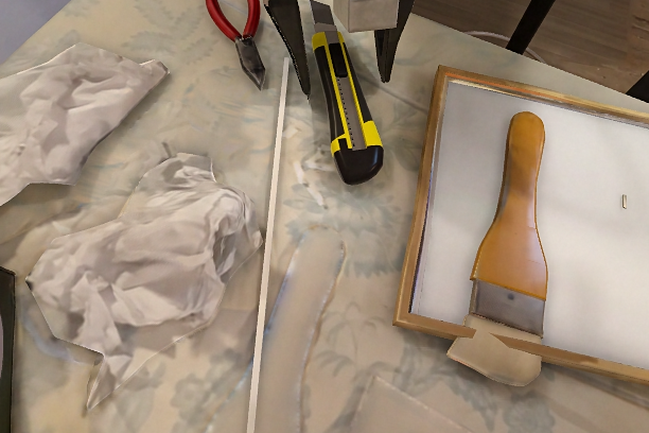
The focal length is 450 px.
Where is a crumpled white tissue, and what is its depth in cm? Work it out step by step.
Position in the image: (88, 290)
Edges: (109, 221), (190, 333)
Span in the image = √((190 − 109)² + (333 − 221)²) = 138 px
Real span ≈ 8.5 cm
Distance from the camera = focal length × real span ÷ span in the image = 450 × 8.5 ÷ 138 = 27.7 cm
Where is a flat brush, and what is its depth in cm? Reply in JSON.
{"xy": [496, 269], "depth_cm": 29.5}
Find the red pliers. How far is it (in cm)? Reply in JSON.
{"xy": [243, 48], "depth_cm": 36.6}
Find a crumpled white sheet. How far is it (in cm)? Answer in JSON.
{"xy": [44, 120], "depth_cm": 28.8}
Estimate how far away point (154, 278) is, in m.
0.271
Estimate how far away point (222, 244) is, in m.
0.270
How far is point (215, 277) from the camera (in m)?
0.278
